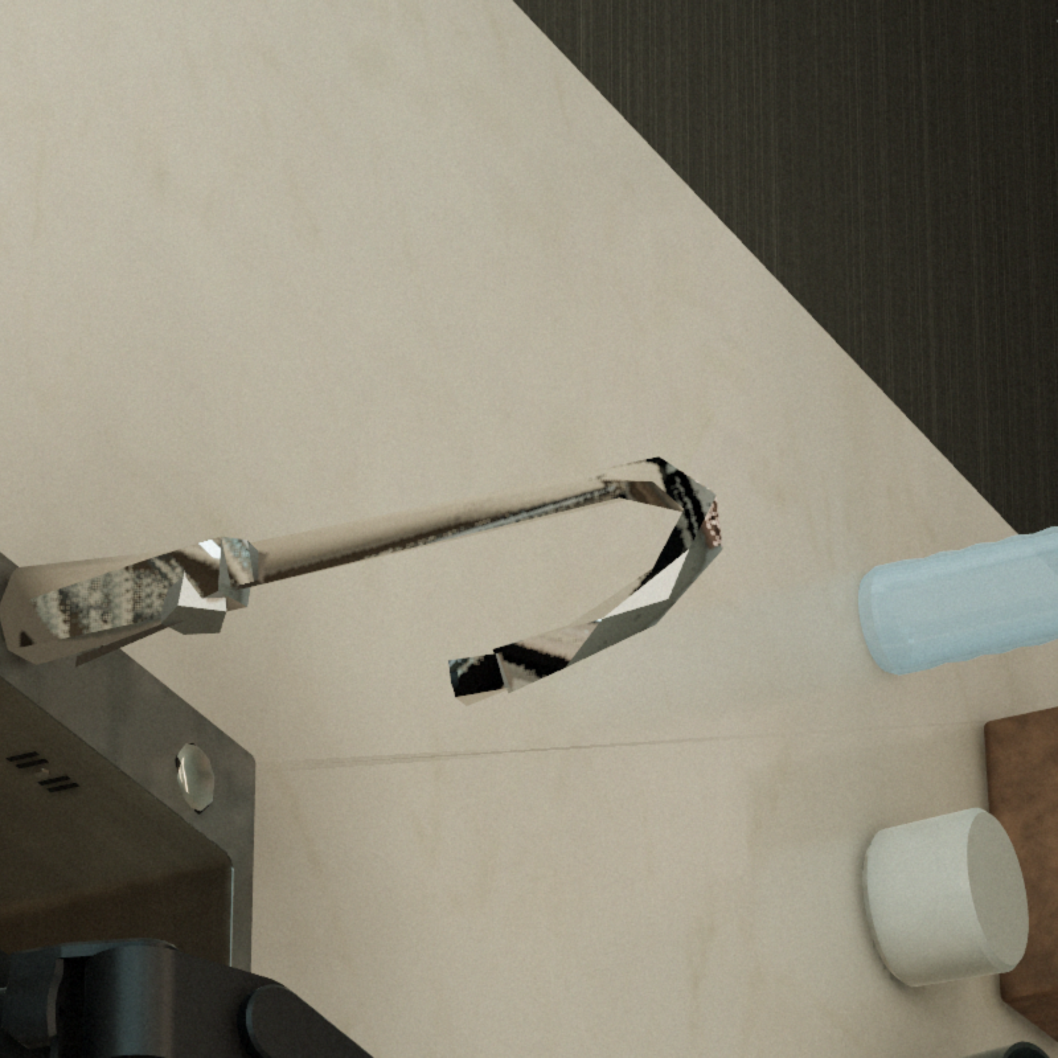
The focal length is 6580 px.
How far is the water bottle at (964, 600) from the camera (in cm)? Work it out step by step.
Physical span ≈ 7.7 cm
Opposite edges: (953, 550), (977, 657)
Span in pixels = √((977 - 953)² + (657 - 550)²) = 110 px
Distance = focal length × physical span / span in pixels = 6580 × 7.7 / 110 = 460.6 cm
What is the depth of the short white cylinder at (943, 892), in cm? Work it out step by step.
Physical span ≈ 11.3 cm
Opposite edges: (929, 818), (961, 979)
Span in pixels = √((961 - 929)² + (979 - 818)²) = 164 px
Distance = focal length × physical span / span in pixels = 6580 × 11.3 / 164 = 453.4 cm
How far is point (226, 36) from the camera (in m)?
3.94
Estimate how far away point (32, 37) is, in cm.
371.4
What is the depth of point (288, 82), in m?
4.00
